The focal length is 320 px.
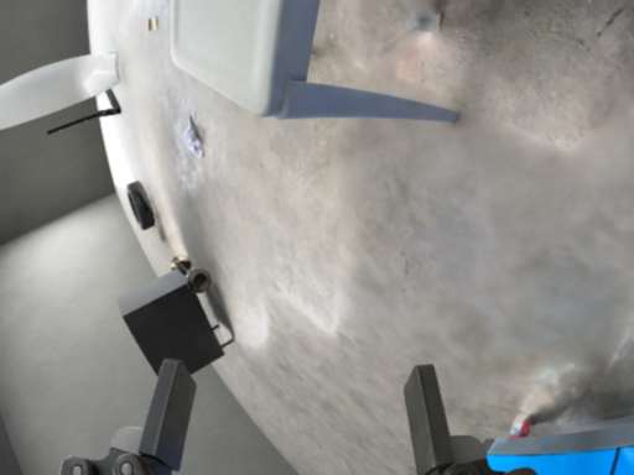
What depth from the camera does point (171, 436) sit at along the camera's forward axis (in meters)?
0.09

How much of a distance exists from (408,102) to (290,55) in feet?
0.75

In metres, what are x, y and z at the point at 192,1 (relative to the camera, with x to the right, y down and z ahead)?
(-0.189, -0.359, 0.371)

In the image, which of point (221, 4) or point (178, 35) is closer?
point (221, 4)

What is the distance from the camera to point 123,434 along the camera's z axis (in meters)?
0.08

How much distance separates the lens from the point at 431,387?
3.71 inches

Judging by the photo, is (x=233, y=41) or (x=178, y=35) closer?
(x=233, y=41)

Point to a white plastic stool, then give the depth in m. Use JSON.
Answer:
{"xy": [224, 57], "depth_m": 0.367}

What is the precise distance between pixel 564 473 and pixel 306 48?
2.768 feet

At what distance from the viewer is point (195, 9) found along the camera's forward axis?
0.37 metres

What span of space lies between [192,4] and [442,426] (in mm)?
556

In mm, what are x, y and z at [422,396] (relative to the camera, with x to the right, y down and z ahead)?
(35, 52, 92)

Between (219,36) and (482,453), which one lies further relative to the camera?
(219,36)

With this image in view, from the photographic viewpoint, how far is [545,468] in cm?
42.8

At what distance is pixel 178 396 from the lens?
3.80 inches

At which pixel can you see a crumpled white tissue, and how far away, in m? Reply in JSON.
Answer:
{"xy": [188, 135], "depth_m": 1.562}

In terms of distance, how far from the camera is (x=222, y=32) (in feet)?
1.15

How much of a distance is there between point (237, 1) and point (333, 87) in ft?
0.53

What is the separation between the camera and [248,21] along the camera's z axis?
0.30m
